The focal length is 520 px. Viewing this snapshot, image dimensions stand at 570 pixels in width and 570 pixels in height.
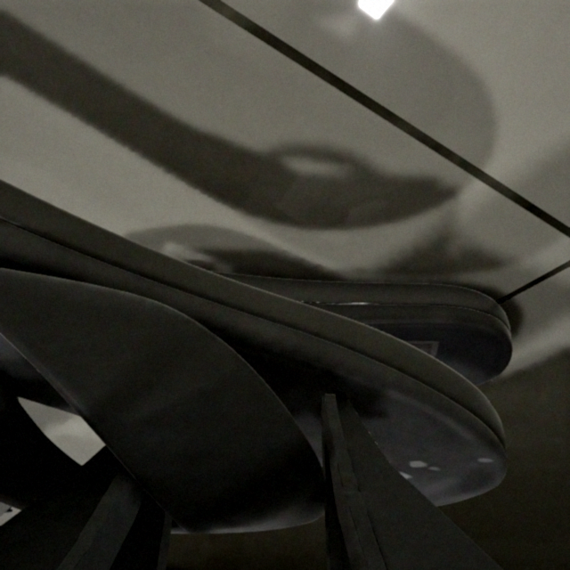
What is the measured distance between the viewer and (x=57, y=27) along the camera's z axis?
17.6cm

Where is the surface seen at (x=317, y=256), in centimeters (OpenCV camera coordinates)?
(1.6, -1.4, 25.7)

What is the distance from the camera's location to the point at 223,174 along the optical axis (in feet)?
0.724

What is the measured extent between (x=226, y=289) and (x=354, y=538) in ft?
0.221

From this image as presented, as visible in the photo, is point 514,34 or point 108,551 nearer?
point 108,551

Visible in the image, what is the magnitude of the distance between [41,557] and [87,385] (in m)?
0.027

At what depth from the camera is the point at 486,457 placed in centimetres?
15.6

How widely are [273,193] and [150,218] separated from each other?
6.3 cm

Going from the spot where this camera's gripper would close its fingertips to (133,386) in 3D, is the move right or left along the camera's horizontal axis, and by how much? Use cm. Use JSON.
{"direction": "left", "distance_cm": 1.9}

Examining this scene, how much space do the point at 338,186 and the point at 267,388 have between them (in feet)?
0.421

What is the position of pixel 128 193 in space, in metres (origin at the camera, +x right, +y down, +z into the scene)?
(-0.070, -0.041, 0.236)

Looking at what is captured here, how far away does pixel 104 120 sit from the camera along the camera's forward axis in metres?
0.205

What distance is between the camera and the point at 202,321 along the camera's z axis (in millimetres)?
125

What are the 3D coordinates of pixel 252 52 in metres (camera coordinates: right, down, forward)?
(-0.011, -0.078, 0.176)

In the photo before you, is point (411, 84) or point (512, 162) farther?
point (512, 162)

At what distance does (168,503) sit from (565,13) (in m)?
0.170

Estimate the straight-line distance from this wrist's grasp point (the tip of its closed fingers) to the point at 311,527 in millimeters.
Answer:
660

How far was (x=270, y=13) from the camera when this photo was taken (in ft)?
0.541

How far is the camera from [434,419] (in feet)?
0.475

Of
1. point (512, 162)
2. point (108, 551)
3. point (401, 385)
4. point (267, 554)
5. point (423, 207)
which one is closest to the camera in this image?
point (108, 551)

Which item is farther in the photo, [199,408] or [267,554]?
[267,554]

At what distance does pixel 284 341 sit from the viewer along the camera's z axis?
130mm

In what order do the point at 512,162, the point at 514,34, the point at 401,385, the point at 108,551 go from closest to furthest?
the point at 108,551 → the point at 401,385 → the point at 514,34 → the point at 512,162

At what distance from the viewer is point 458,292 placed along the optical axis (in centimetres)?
25.9

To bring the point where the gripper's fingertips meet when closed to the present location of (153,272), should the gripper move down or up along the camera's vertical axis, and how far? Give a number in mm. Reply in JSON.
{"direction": "up", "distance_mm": 35}

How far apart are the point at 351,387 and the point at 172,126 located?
0.126 metres

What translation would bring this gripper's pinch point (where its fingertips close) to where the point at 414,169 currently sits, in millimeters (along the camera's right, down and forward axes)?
(60, -78, 70)
